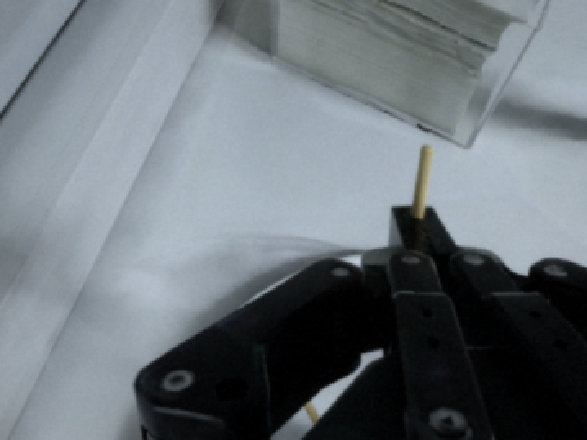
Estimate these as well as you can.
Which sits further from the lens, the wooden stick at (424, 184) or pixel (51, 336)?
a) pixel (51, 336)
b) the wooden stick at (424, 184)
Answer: a
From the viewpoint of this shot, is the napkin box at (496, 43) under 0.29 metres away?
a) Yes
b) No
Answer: b
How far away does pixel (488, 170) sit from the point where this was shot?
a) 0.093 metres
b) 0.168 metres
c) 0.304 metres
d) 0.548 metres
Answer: d
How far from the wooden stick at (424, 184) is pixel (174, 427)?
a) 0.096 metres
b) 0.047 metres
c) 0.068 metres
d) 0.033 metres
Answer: a
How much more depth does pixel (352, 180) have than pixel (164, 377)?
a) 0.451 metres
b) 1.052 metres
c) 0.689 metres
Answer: a
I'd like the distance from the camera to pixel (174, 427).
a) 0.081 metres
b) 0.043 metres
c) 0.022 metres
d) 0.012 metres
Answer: a
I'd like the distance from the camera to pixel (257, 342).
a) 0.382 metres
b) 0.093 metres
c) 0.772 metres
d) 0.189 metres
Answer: b
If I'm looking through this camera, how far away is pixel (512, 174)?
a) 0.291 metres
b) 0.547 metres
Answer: b
